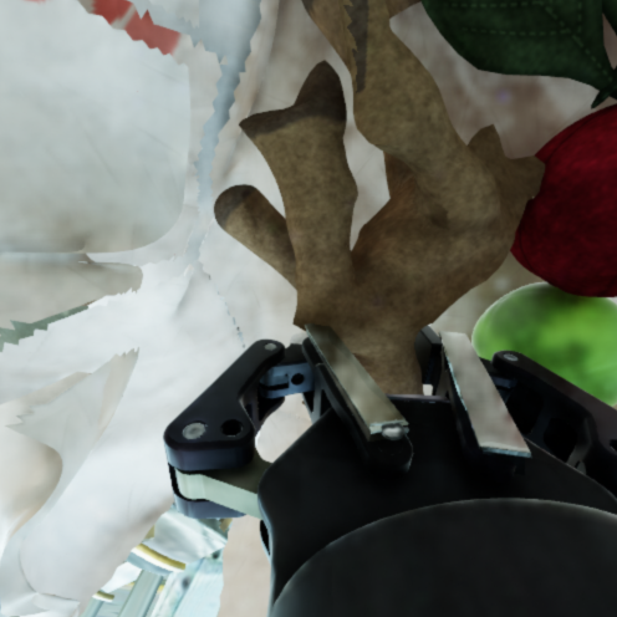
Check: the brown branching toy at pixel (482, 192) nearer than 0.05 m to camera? No
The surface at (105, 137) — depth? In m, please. 0.103
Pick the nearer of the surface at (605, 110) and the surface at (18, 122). surface at (18, 122)
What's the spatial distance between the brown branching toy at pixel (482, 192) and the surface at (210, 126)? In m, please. 0.160
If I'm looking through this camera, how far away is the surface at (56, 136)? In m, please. 0.095
